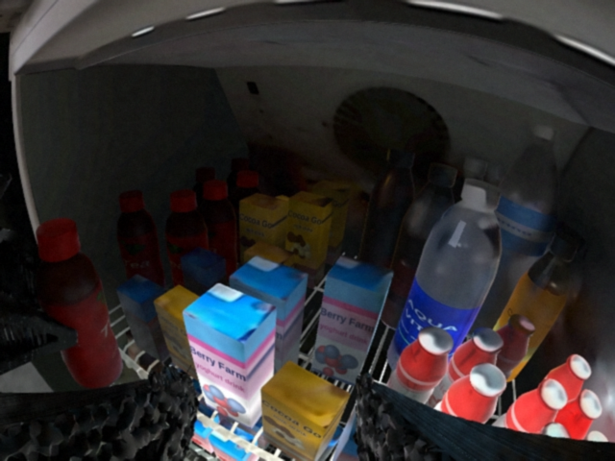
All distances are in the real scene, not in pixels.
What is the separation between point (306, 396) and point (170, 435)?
0.119m

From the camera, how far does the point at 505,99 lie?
228mm

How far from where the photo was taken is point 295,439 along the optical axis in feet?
0.526

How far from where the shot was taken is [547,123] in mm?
220

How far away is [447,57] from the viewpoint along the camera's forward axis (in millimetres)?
141

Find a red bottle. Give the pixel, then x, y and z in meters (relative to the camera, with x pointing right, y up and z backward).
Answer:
[86,304], at (-0.140, -0.047, -0.142)

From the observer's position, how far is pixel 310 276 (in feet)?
1.247

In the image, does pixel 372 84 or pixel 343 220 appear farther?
pixel 343 220

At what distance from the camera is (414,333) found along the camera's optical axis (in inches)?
9.15

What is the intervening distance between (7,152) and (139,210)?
191 mm

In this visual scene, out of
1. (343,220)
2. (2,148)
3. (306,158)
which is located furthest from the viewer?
(306,158)

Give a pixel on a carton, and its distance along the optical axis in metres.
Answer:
(341, 336), 0.230 metres

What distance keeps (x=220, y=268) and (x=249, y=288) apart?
10.6 centimetres

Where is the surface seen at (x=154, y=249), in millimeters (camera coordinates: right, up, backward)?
(-180, -22, -308)

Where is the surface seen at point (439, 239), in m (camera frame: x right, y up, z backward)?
(0.100, -0.007, -0.205)

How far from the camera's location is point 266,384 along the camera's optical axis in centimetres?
15.9

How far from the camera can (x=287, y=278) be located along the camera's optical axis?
0.677 ft

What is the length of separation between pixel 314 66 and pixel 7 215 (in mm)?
413

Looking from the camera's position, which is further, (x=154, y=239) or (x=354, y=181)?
(x=354, y=181)
